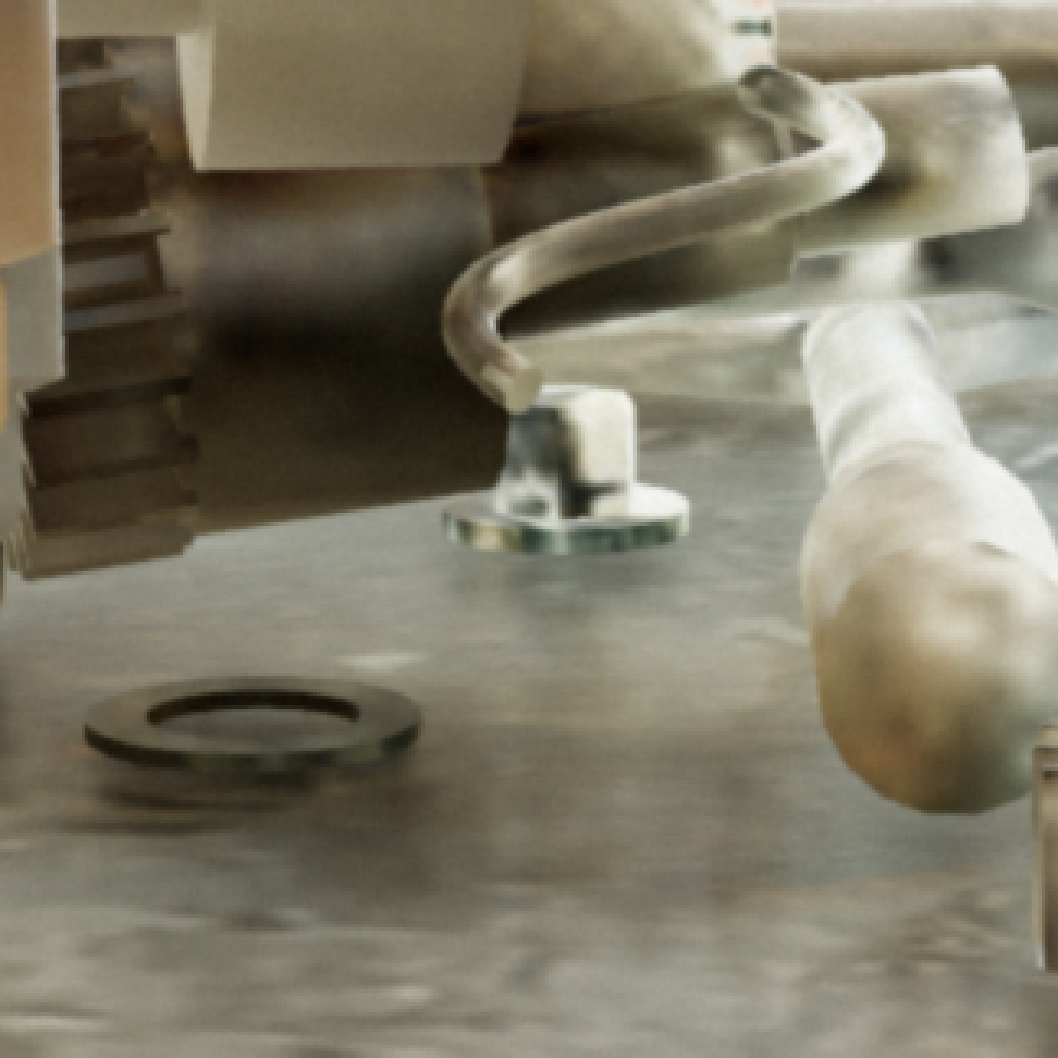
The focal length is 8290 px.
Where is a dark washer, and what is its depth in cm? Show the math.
Position in the image: (132, 733)
Edges: (84, 724), (421, 724)
Size in pixels = 421 − 84 = 337 px
Physical size ≈ 2.2 cm
Distance = focal length × physical size ÷ size in pixels = 8290 × 2.2 ÷ 337 = 54.1 cm
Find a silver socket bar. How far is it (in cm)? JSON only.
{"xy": [922, 592], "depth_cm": 51.0}
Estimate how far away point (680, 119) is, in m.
0.58
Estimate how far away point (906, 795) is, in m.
0.51
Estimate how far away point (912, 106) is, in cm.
58.2
